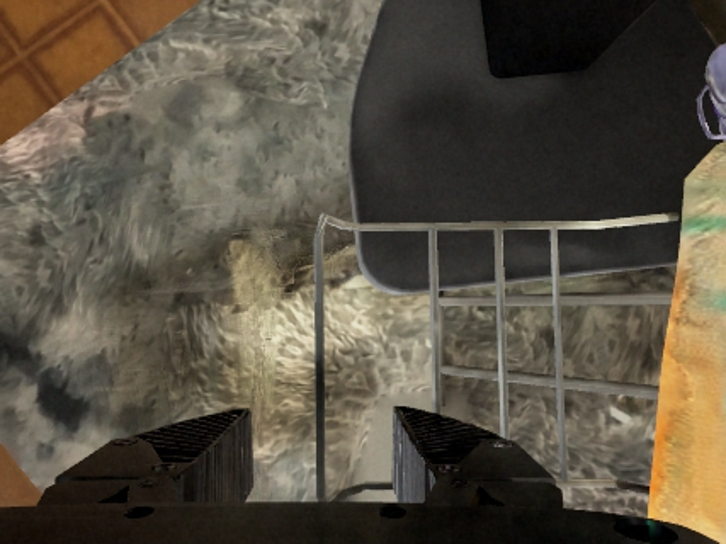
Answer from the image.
nearer to lens (the ironing board at (689, 483) / the surface at (682, 114)):
The ironing board at (689, 483)
camera depth of the surface at (468, 73):
0.713 meters
the surface at (687, 476) to the ironing board at (689, 483) dist:
0.003 meters
the surface at (687, 476) z-depth:
0.204 meters
distance from camera to the surface at (135, 106):
0.963 meters
estimated depth of the surface at (502, 220):
0.701 meters
line length the surface at (165, 24) to the surface at (502, 220):
0.812 meters
